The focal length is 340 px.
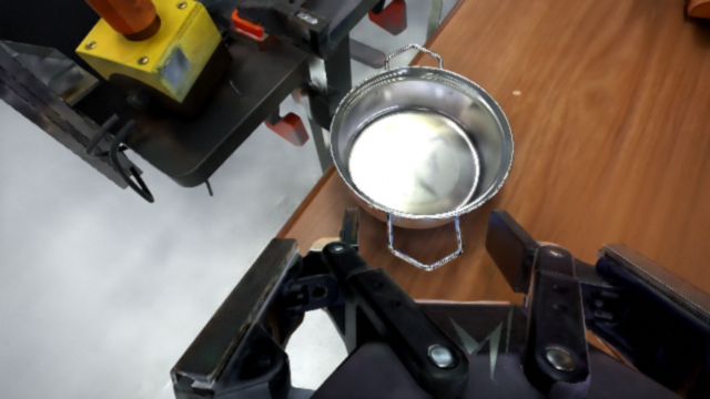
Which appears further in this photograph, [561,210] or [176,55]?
[176,55]

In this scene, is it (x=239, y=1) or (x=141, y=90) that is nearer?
(x=141, y=90)

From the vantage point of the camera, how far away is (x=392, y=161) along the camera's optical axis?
21.2cm

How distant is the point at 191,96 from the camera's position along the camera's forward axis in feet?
0.920

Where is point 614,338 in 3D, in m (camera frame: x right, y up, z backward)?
(0.086, -0.046, -0.111)

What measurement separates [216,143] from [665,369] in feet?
0.954

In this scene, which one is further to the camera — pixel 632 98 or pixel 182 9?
pixel 182 9

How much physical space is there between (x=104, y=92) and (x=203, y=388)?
1.116ft

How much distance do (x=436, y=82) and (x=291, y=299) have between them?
0.156 metres

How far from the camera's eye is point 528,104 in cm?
22.9

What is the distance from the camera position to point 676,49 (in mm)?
246

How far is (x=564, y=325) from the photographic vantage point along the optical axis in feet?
0.264

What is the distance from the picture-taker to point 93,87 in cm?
30.8

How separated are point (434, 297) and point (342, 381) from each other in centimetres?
11.5

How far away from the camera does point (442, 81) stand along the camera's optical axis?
20.3 cm

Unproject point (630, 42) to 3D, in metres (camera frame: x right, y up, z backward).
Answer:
(0.206, 0.117, -0.250)

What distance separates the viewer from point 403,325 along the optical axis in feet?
0.263
